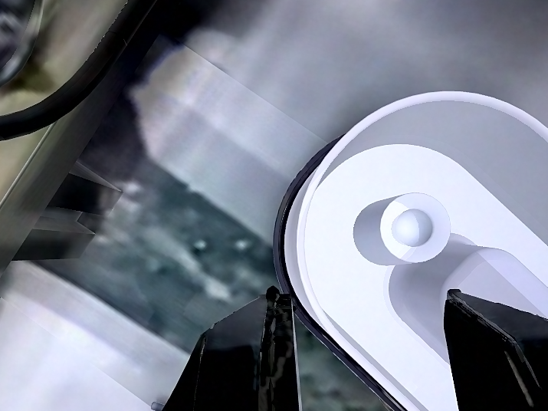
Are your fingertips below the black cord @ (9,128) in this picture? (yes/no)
Yes.
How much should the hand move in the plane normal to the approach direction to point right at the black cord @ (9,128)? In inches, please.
The alignment correction needed for the black cord @ (9,128) in gripper coordinates is 2.4 inches to the left and 0.8 inches up.
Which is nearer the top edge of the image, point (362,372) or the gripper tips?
The gripper tips are nearer the top of the image than point (362,372).
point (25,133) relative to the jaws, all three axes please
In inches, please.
Head 2.3 inches to the left, 0.7 inches up and 0.9 inches forward.
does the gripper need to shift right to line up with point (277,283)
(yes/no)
No
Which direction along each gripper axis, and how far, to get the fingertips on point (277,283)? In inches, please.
The TCP reaches point (277,283) after a tool-frame translation of 0.5 inches to the left, 3.2 inches down and 5.3 inches forward.
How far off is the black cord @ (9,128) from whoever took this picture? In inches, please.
Somewhere near 4.6 inches.
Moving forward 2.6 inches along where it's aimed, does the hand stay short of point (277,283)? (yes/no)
Yes
